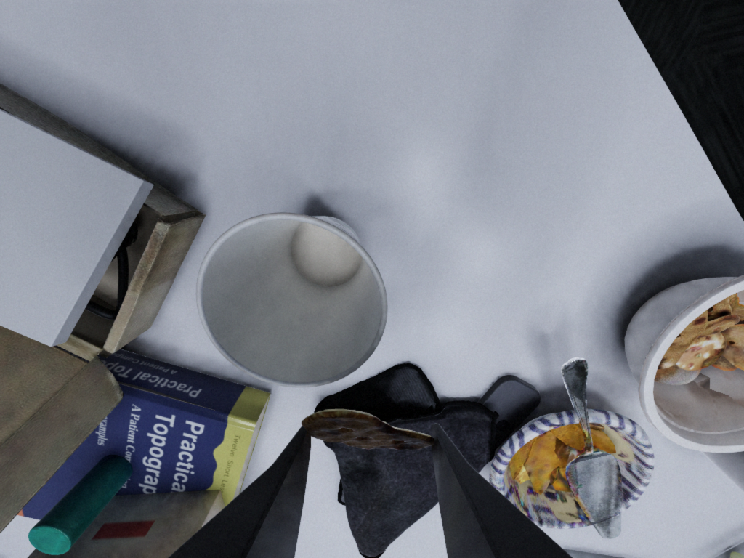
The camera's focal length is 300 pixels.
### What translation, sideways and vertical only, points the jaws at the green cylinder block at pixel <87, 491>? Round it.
22cm to the left, 10cm down

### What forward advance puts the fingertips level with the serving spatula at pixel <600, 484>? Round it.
15cm

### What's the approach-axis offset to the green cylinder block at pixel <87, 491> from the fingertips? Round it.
10cm

